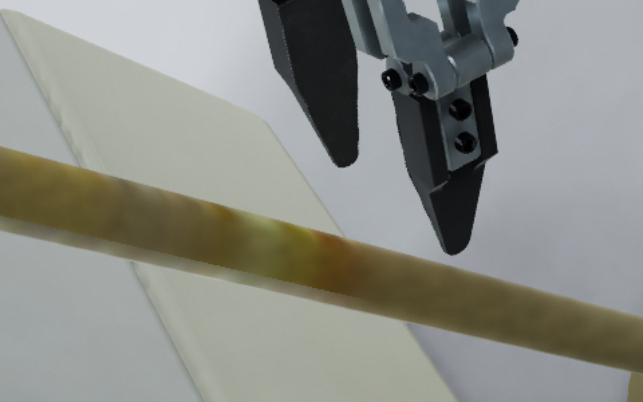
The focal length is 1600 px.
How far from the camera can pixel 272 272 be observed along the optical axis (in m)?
0.428

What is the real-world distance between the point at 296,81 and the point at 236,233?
5.1 centimetres

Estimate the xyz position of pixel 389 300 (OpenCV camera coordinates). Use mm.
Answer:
(19, 28, 458)

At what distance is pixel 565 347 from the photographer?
1.682ft

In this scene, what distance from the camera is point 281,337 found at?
670mm

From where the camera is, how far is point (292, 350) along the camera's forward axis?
0.666 metres

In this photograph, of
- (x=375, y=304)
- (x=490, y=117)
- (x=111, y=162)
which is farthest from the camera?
(x=111, y=162)

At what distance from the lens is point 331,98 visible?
45.3 cm

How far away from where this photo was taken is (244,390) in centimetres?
60.9

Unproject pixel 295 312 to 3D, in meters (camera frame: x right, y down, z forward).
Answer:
(-0.011, 0.049, 0.699)

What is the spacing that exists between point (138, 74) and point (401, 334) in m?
0.198

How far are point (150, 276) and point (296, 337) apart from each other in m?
0.072

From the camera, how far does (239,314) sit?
66.3cm

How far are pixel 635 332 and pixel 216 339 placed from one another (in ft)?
0.578

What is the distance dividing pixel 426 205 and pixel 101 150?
33.0cm

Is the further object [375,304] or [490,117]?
[375,304]

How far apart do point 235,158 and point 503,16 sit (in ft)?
1.484

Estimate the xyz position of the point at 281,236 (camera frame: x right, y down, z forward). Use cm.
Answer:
(-1.1, 0.9, 43.0)

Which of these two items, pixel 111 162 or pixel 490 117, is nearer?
pixel 490 117

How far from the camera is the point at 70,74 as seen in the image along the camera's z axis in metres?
0.770

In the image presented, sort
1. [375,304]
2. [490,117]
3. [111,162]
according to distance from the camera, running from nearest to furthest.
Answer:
[490,117], [375,304], [111,162]

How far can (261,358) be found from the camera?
641 mm
